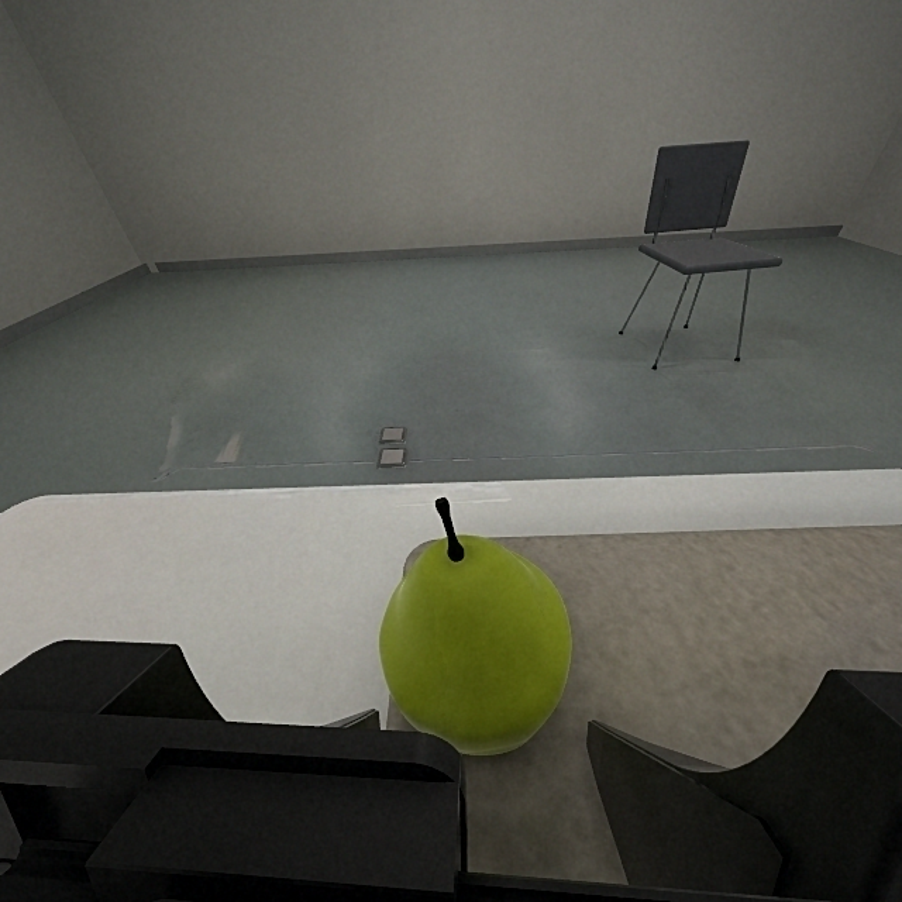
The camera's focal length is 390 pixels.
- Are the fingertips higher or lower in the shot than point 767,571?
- lower
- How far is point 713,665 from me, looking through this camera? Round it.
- 16 centimeters
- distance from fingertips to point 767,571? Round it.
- 16 centimeters
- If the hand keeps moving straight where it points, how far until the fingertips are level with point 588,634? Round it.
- 4 centimeters
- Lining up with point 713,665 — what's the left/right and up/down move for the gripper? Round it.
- 10 centimeters right / 0 centimeters up
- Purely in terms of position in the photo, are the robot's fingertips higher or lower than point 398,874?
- higher
